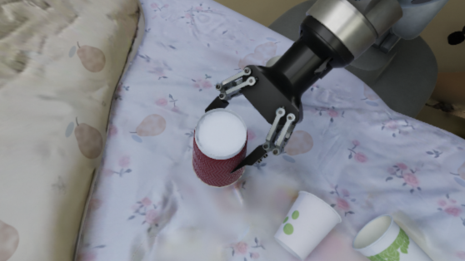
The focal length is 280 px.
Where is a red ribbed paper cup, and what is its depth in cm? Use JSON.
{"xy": [210, 148], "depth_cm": 32.6}
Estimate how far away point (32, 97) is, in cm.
46.6
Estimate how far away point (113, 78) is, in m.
0.531
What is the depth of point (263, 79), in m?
0.329
